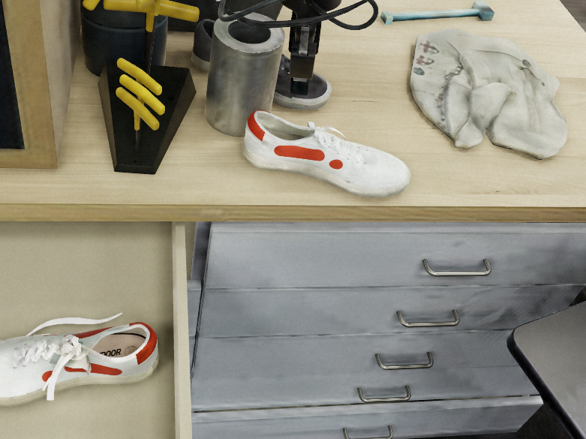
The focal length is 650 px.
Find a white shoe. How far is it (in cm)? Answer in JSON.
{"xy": [359, 161], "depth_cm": 89.5}
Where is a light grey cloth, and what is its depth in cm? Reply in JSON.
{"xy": [443, 75], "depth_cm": 112.9}
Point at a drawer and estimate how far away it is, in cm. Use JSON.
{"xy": [229, 314], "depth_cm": 104.7}
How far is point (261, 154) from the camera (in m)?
0.91
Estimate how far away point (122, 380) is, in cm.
83.0
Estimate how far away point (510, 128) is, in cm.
104.6
